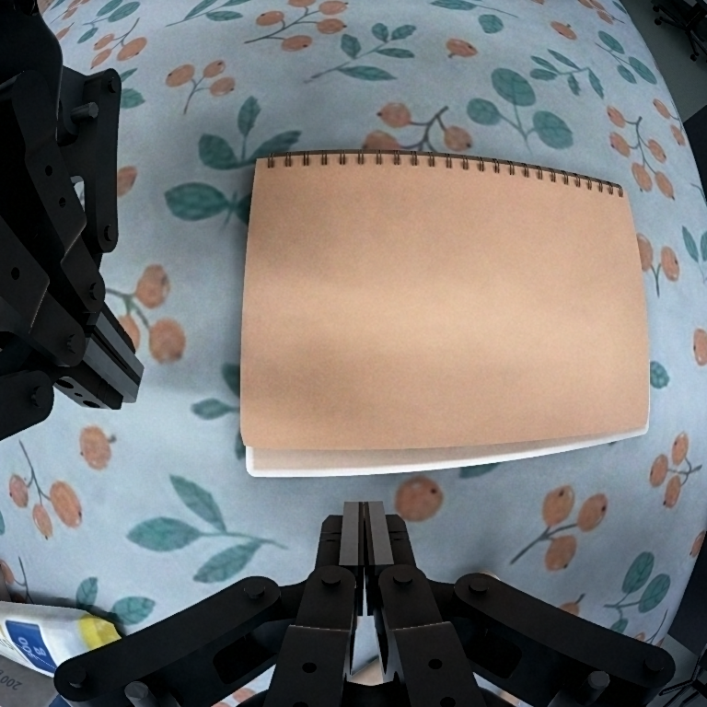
The brown spiral notebook at <417, 358> and the spot at <558, 14> sit about thirty-four centimetres from each other.
Of the spot at <75, 636> and the spot at <558, 14>, the one in front from the camera's view is the spot at <75, 636>.
The brown spiral notebook at <417, 358> lies at roughly fourteen centimetres from the camera.
The estimated depth of the spot at <533, 388> from the camera is fourteen centimetres.
